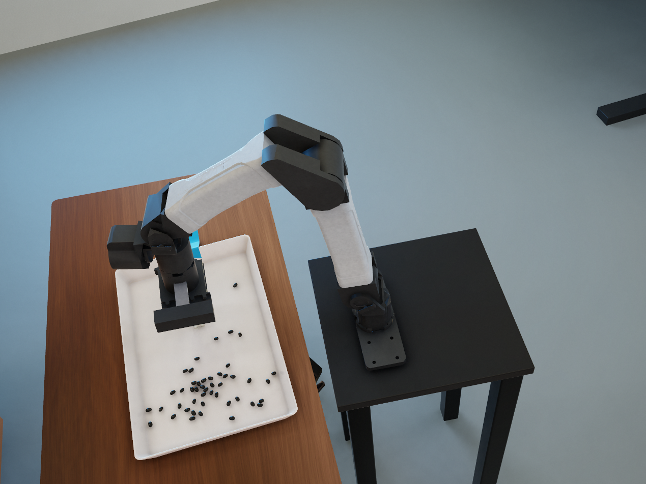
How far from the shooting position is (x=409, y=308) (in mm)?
1275

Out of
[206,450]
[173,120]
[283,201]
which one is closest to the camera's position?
[206,450]

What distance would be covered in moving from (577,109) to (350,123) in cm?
85.2

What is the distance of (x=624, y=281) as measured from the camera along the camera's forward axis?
2140 mm

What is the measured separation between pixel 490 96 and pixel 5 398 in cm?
200.3

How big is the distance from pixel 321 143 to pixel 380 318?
36.8 centimetres

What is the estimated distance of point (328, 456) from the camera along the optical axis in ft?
3.612

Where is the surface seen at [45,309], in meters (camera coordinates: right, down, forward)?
(-0.891, 0.218, 2.272)

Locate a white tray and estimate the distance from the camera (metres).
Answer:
[148,369], 1.229 metres

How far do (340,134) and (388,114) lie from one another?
0.210 m

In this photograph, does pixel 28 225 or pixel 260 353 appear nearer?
pixel 260 353

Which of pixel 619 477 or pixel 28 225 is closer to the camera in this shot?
pixel 619 477

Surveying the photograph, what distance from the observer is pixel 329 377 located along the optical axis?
2020 millimetres

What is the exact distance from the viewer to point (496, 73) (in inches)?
111.65

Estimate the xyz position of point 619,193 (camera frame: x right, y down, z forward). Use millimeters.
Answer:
(992, -161, 2366)

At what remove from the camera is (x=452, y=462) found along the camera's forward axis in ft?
6.001

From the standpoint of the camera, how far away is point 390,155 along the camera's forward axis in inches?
101.79

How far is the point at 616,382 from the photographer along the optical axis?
1.930 meters
